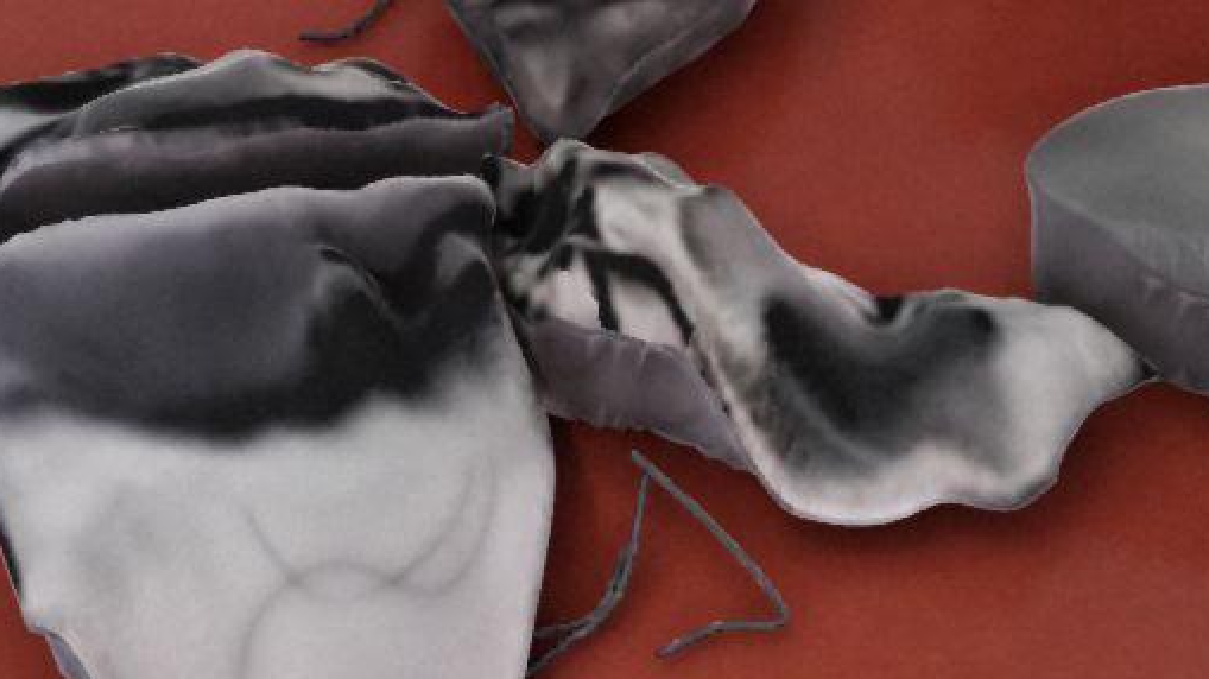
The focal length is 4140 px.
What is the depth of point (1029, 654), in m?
0.962
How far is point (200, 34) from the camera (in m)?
1.054
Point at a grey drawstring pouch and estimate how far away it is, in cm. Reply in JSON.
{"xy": [250, 594], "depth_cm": 92.5}
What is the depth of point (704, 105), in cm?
104.7
